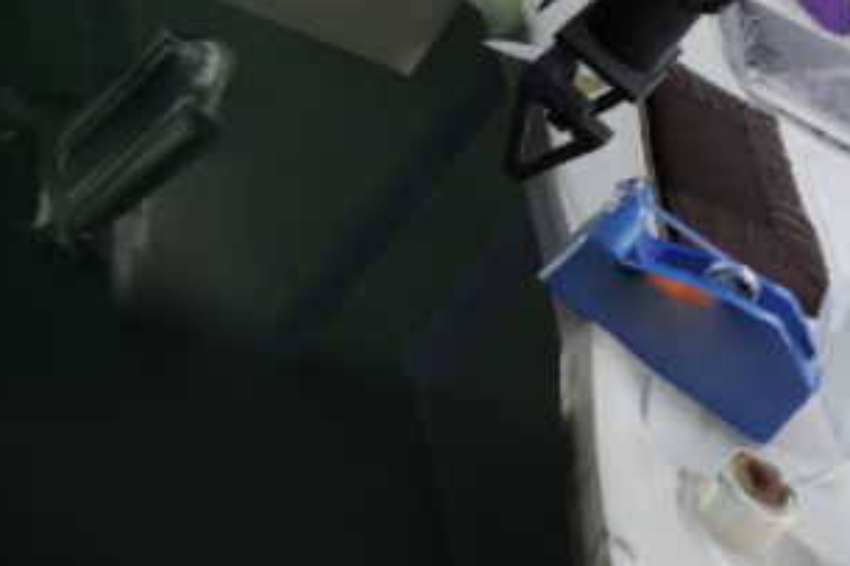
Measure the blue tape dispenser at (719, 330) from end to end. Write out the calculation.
Real span ≈ 22.1 cm
Endpoints: (583, 223), (807, 399)
Span in the image = √((807 − 583)² + (399 − 223)²) = 285 px
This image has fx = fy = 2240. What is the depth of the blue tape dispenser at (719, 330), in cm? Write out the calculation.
Distance = focal length × real span ÷ span in the image = 2240 × 22.1 ÷ 285 = 173.7 cm
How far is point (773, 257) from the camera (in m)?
1.94
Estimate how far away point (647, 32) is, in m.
1.38
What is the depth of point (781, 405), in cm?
174.6
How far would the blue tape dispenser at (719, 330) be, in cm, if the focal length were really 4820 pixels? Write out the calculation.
Distance = focal length × real span ÷ span in the image = 4820 × 22.1 ÷ 285 = 373.8 cm
